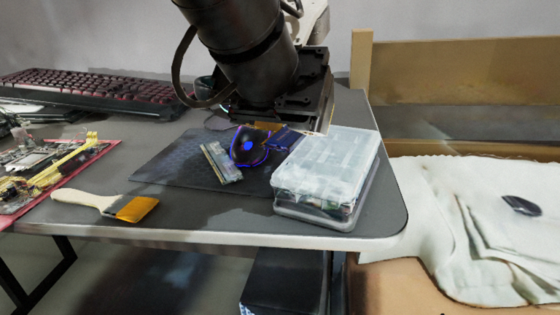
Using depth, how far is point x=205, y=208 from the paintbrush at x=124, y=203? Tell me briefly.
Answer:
Just about 10.1 centimetres.
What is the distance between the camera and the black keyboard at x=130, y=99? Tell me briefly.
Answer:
The camera is 64.0 centimetres from the black keyboard at x=130, y=99.
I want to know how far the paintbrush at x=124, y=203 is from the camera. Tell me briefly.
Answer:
Depth: 37.3 centimetres.
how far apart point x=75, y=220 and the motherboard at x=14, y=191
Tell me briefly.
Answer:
My estimate is 11.6 centimetres.
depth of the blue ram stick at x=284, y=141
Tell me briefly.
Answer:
30.1 centimetres from the camera.
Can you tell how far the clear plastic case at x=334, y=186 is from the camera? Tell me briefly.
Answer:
Depth: 30.5 centimetres.
